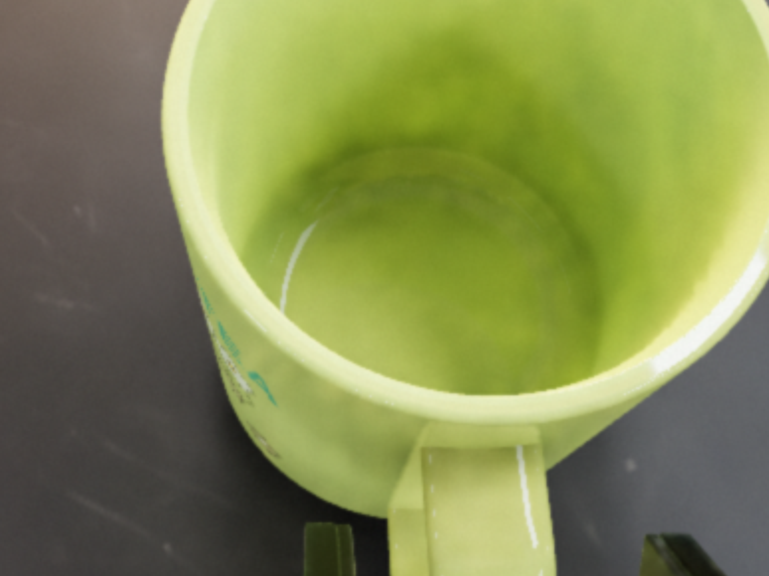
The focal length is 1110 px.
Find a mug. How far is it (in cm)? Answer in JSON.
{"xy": [595, 157], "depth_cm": 20.6}
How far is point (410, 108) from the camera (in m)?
0.220
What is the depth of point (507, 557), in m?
0.150
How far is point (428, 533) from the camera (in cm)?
15.3
